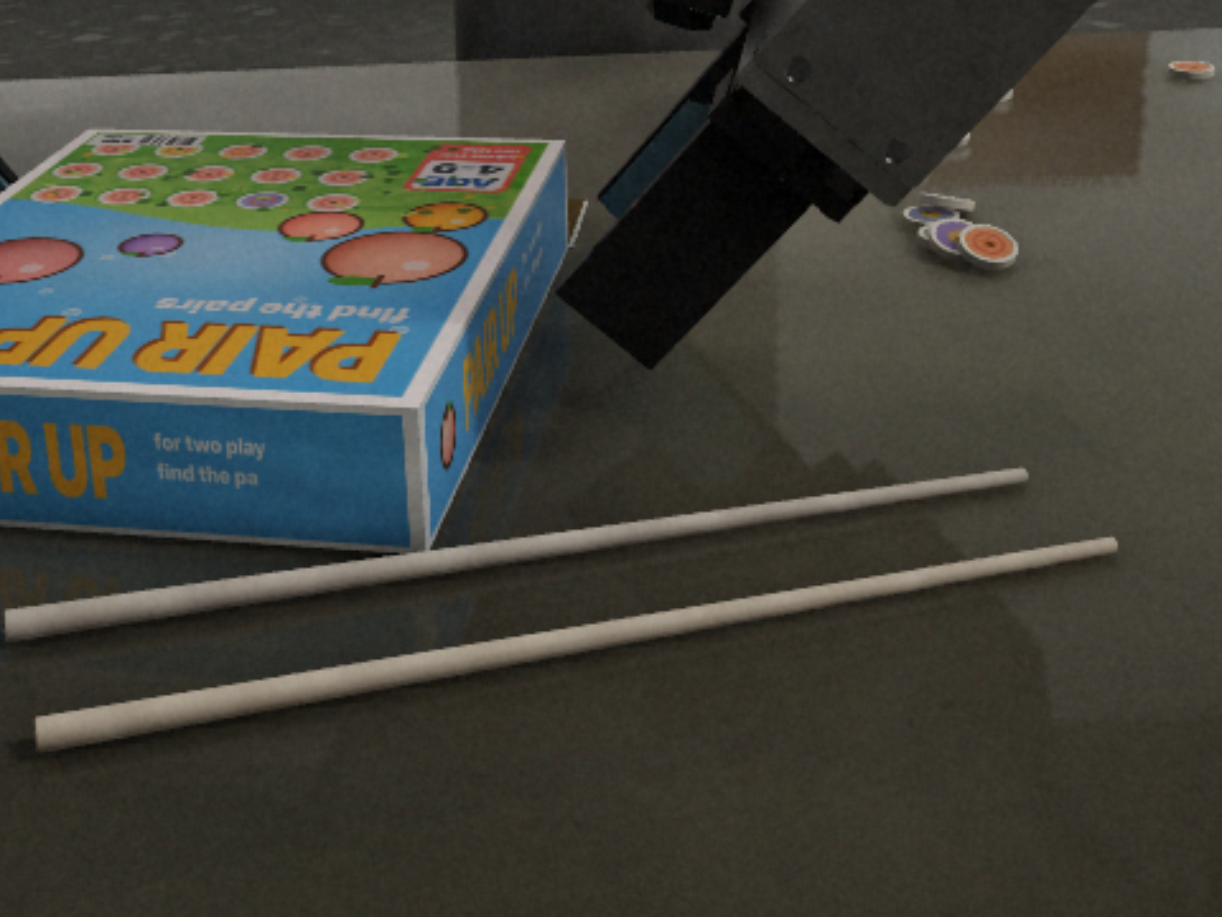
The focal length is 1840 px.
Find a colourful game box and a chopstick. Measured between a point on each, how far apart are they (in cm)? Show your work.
Colourful game box: pixel (6, 350), depth: about 41.3 cm
Chopstick: pixel (187, 709), depth: about 33.3 cm
Gap in the image plane: about 7.9 cm
Depth gap = 41.3 - 33.3 = 8.0 cm
Straight-line distance = sqrt(gap in the image plane^2 + depth gap^2) = sqrt(7.9^2 + 8.0^2) = 11.2 cm
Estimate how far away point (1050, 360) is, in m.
0.474
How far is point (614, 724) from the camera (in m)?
0.332
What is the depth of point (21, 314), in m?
0.433
